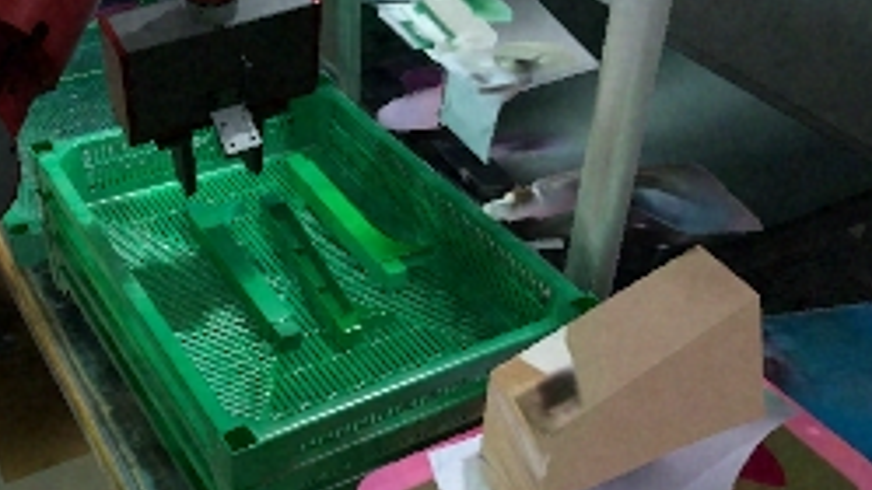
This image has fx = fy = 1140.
longest side of the brown cardboard box at (677, 327):
20cm
the green tray at (267, 439) distance from lens:
72cm
which nearer the brown cardboard box at (677, 327) vs the bright green bar at (344, 225):
The brown cardboard box
